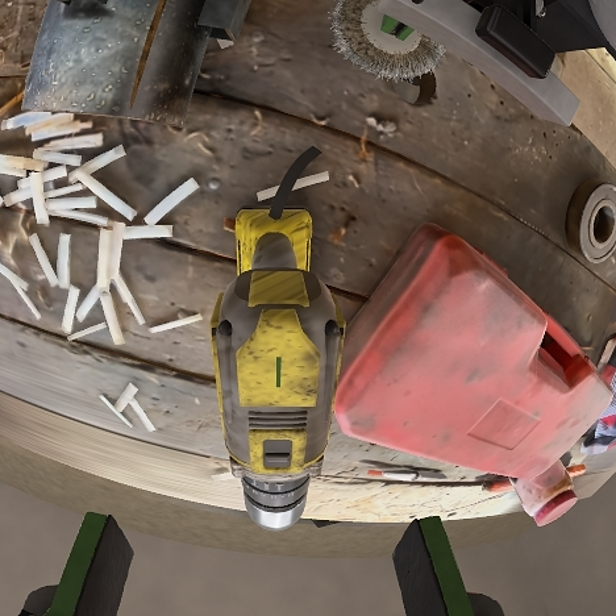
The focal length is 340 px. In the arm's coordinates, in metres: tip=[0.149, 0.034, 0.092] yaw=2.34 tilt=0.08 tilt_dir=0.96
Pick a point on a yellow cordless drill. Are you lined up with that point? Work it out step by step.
Yellow cordless drill: pixel (279, 304)
Where the gripper would land: (262, 422)
Error right in the image ≈ 0.007 m
Error up in the image ≈ 0.049 m
Image right, in the arm's axes = (cos(yaw), sin(yaw)) = (cos(2.34), sin(2.34)) = (-0.696, 0.718)
Image up, in the arm's axes = (-sin(yaw), cos(yaw)) = (-0.718, -0.696)
Move = error right · image right + error up · image up = 0.007 · (-0.696, 0.718) + 0.049 · (-0.718, -0.696) = (-0.040, -0.029) m
Target = tip + move = (0.149, 0.034) + (-0.040, -0.029) = (0.109, 0.005) m
Length of the move = √((-0.040)² + (-0.029)²) = 0.049 m
Lined up (within 0.02 m)? 0.049 ≥ 0.02, so no
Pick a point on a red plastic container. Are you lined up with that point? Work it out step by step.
Red plastic container: pixel (446, 327)
Where the gripper would land: (262, 422)
Error right in the image ≈ 0.160 m
Error up in the image ≈ -0.041 m (measured parallel to the ground, though from here the point appears above the landing spot)
Image right, in the arm's axes = (cos(yaw), sin(yaw)) = (cos(2.34), sin(2.34)) = (-0.696, 0.718)
Image up, in the arm's axes = (-sin(yaw), cos(yaw)) = (-0.718, -0.696)
Move = error right · image right + error up · image up = 0.160 · (-0.696, 0.718) + (-0.041) · (-0.718, -0.696) = (-0.082, 0.143) m
Target = tip + move = (0.149, 0.034) + (-0.082, 0.143) = (0.067, 0.177) m
Length of the move = √((-0.082)² + 0.143²) = 0.165 m
Lined up (within 0.02 m)? 0.165 ≥ 0.02, so no
